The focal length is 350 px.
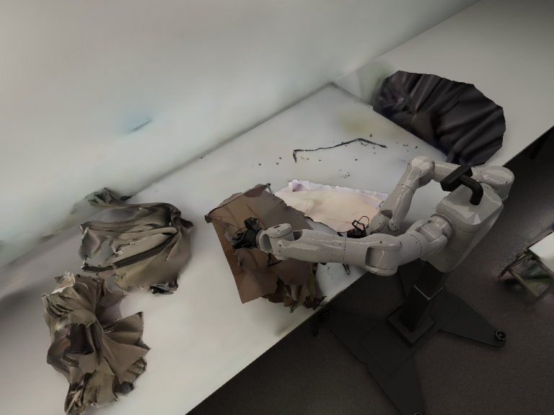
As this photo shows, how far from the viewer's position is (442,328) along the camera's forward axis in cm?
226.2

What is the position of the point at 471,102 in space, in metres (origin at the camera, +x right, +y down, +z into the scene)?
(1.139, -0.615, 2.075)

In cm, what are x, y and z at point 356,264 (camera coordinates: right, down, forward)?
(24.3, 17.5, 107.9)

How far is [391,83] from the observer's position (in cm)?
227.7

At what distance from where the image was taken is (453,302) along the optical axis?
7.732ft

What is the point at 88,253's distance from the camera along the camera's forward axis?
63.04 inches

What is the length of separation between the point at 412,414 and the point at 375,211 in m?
1.193

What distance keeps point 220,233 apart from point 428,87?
1608mm

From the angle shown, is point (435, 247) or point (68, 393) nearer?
point (435, 247)

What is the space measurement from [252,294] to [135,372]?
1.974ft

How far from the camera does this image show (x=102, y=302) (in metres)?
1.667

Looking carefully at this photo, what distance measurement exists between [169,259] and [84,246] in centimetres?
37.3

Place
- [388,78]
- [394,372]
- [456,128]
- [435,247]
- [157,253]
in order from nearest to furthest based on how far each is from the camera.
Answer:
1. [435,247]
2. [157,253]
3. [456,128]
4. [394,372]
5. [388,78]

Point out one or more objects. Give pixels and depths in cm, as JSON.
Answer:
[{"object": "stool", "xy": [545, 258], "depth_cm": 206.2}]

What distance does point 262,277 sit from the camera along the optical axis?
139.3cm

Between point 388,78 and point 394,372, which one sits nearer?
point 394,372

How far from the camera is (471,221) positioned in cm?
123.7

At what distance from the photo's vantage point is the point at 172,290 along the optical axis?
5.516ft
